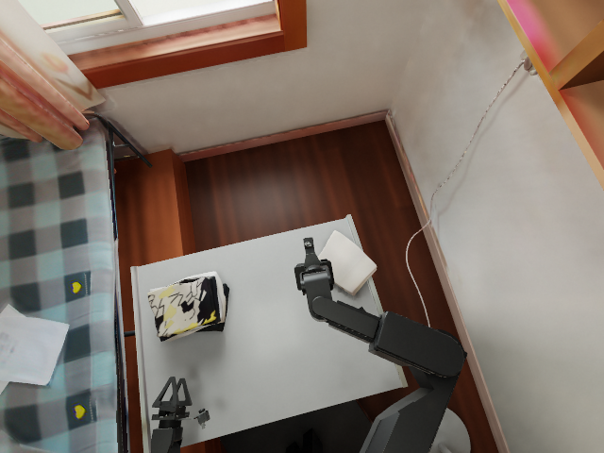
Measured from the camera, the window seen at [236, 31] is 120.8 centimetres away.
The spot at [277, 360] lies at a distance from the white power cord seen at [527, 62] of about 116.4 centimetres.
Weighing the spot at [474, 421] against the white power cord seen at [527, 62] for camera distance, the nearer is the white power cord seen at [527, 62].
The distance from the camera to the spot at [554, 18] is 61.3 centimetres.
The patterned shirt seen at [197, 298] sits 93.0 centimetres from the camera.
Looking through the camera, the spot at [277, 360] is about 97.2 centimetres away.
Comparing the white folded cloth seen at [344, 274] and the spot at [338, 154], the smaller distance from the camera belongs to the white folded cloth seen at [344, 274].
